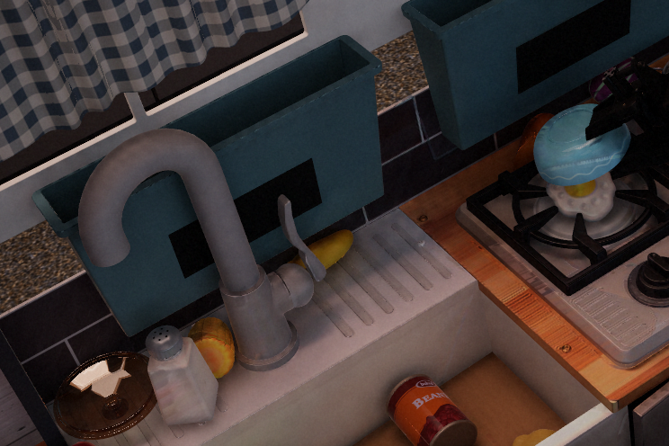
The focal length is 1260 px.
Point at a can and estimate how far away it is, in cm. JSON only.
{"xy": [406, 404], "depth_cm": 95.3}
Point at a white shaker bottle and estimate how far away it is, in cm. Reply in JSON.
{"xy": [191, 400], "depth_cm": 89.6}
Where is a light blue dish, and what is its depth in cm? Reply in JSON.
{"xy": [594, 158], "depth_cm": 92.3}
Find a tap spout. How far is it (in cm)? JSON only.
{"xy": [149, 145], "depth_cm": 78.7}
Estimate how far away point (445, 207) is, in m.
1.03
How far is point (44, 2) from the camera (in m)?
0.78
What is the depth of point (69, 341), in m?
0.93
